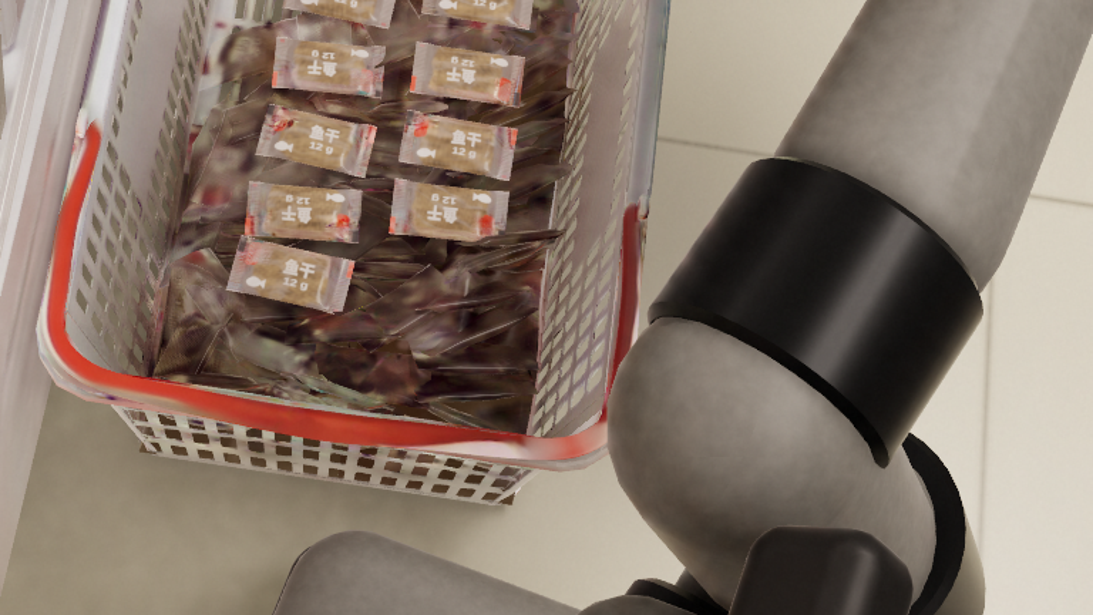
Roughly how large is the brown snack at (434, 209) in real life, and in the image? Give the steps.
True size ≈ 7.3 cm
Edges: (391, 205), (506, 218)
Size in the image = √((506 - 391)² + (218 - 205)²) = 116 px
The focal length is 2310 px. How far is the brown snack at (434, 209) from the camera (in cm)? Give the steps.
Depth = focal length · true size / size in the image = 2310 · 7.3 / 116 = 145.4 cm
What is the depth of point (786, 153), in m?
0.719
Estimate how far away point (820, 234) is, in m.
0.683
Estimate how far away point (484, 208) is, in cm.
145.8
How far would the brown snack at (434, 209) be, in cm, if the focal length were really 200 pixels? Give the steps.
Depth = focal length · true size / size in the image = 200 · 7.3 / 116 = 12.6 cm
